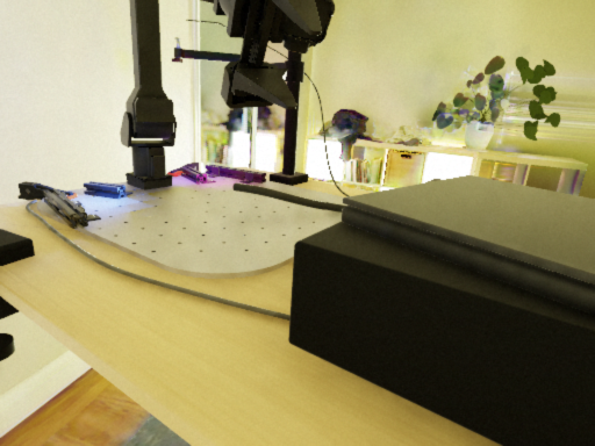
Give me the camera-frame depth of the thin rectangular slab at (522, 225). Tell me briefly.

Estimated at 11.0 inches.

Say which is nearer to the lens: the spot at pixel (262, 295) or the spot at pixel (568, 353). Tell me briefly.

The spot at pixel (568, 353) is closer.

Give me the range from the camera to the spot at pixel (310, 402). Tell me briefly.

Depth: 10.1 inches.

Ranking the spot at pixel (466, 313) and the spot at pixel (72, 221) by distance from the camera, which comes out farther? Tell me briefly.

The spot at pixel (72, 221) sits farther back.

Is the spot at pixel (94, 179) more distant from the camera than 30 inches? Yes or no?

Yes

